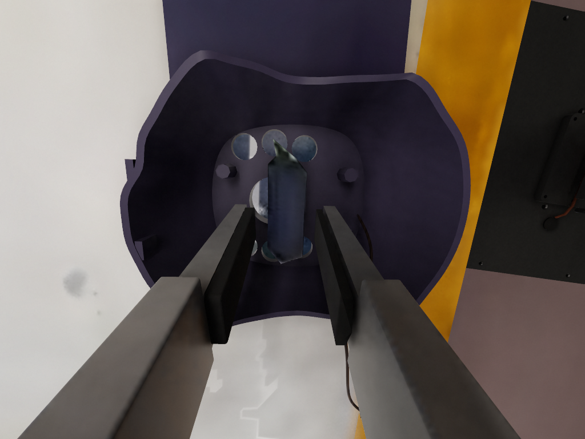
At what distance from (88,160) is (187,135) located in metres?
0.062

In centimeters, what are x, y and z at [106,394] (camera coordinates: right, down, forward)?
(-1.8, 1.7, 2.2)

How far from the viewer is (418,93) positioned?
0.065 metres

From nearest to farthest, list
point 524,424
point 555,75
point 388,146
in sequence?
point 388,146, point 555,75, point 524,424

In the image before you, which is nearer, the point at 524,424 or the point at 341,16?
the point at 341,16

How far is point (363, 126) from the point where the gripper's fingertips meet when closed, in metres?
0.050

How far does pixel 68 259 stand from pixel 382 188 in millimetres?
155

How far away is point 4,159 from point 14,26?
56 mm

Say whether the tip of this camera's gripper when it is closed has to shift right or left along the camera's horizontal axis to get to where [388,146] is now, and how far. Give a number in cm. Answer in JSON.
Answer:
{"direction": "right", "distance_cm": 4.0}

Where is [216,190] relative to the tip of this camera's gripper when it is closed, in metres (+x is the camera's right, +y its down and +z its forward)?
(-0.031, -0.014, 0.018)

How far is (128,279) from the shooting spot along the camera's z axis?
119 millimetres

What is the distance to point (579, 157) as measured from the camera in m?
0.451

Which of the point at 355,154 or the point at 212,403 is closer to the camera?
the point at 355,154

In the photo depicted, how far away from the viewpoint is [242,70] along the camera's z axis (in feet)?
0.218

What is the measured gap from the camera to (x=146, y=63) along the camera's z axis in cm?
9.8

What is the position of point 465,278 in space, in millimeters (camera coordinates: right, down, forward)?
(702, 240, 940)

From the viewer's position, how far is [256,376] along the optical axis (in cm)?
13.3

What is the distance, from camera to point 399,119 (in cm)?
7.9

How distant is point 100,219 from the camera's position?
0.112 metres

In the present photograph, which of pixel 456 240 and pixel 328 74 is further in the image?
pixel 328 74

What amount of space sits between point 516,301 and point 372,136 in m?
1.314

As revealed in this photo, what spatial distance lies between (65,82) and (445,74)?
0.164 m

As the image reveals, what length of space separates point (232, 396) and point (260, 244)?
0.098 meters

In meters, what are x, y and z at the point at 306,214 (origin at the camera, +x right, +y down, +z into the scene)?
(0.006, -0.002, 0.106)

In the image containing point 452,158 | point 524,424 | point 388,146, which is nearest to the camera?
point 452,158

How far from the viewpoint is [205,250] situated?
0.178ft

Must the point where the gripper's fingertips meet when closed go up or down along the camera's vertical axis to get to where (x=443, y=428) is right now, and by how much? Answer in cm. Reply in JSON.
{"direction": "down", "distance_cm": 1.7}
